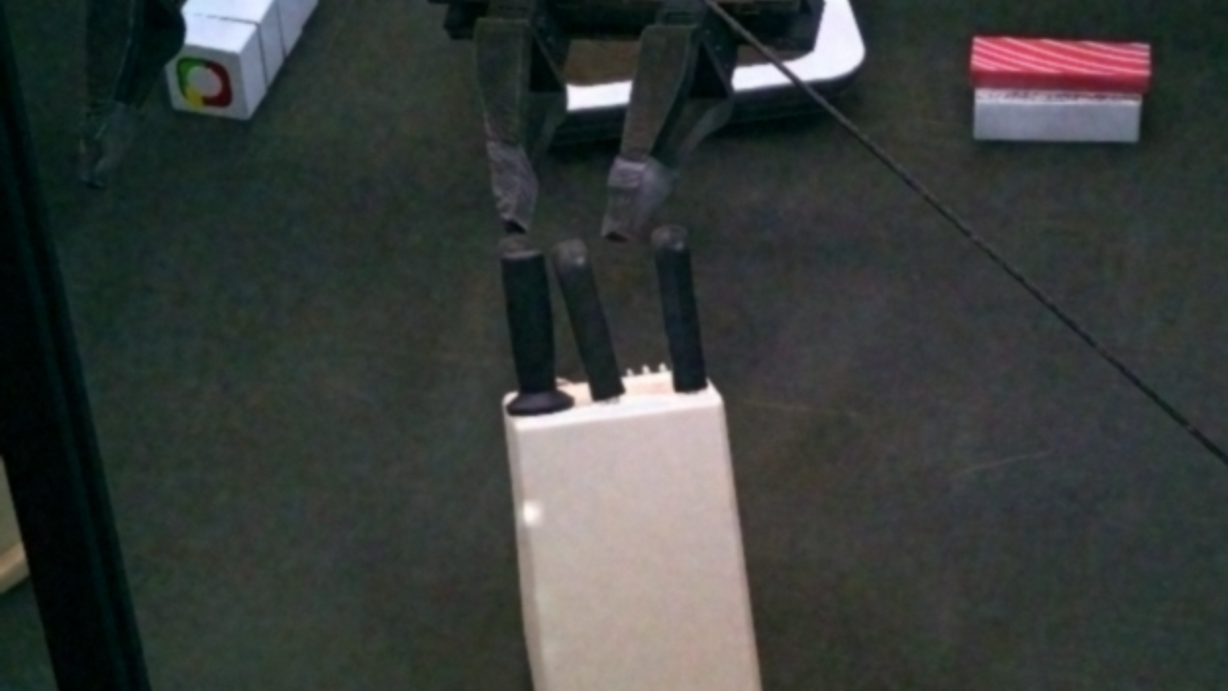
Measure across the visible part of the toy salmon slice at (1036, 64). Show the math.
True span ≈ 7.6 cm
Endpoints: (971, 62), (1151, 69)
Span in pixels = √((1151 - 971)² + (69 - 62)²) = 180 px
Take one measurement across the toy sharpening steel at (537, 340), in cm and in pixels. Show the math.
True span ≈ 5.5 cm
Endpoints: (534, 251), (540, 415)
Span in pixels = √((540 - 534)² + (415 - 251)²) = 164 px
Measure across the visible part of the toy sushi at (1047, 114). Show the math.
True span ≈ 7.0 cm
Endpoints: (975, 114), (1139, 114)
Span in pixels = 1139 - 975 = 164 px
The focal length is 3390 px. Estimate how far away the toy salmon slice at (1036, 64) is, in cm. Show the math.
Depth = focal length · true span / span in pixels = 3390 · 7.6 / 180 = 143.1 cm
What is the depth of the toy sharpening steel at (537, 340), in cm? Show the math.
Depth = focal length · true span / span in pixels = 3390 · 5.5 / 164 = 113.7 cm
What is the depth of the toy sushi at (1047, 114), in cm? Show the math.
Depth = focal length · true span / span in pixels = 3390 · 7.0 / 164 = 144.7 cm
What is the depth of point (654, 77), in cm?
123.7
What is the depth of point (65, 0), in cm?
155.2
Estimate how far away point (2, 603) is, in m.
1.262
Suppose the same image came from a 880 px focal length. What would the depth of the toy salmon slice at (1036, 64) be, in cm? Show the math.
Depth = focal length · true span / span in pixels = 880 · 7.6 / 180 = 37.2 cm
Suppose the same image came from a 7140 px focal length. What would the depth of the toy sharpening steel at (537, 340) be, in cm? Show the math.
Depth = focal length · true span / span in pixels = 7140 · 5.5 / 164 = 239.5 cm
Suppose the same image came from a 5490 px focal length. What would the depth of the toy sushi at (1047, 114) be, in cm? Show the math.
Depth = focal length · true span / span in pixels = 5490 · 7.0 / 164 = 234.3 cm
